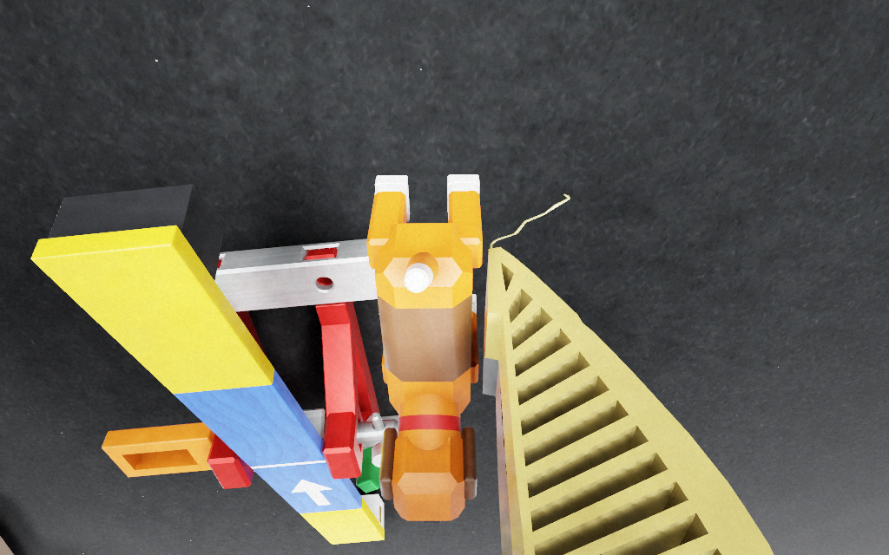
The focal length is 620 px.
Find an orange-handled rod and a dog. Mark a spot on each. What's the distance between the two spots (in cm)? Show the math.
Orange-handled rod: pixel (177, 456), depth ~ 21.2 cm
Dog: pixel (422, 319), depth ~ 7.7 cm
Difference in the image plane ~ 10.6 cm
Depth difference = 21.2 - 7.7 = 13.5 cm
Straight-line distance = sqrt(difference in the image plane**2 + depth difference**2) = sqrt(10.6**2 + 13.5**2) = 17.2 cm
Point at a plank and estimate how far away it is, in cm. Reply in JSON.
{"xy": [205, 349], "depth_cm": 13.9}
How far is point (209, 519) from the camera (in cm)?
30.9
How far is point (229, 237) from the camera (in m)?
0.20
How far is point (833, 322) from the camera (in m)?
0.23
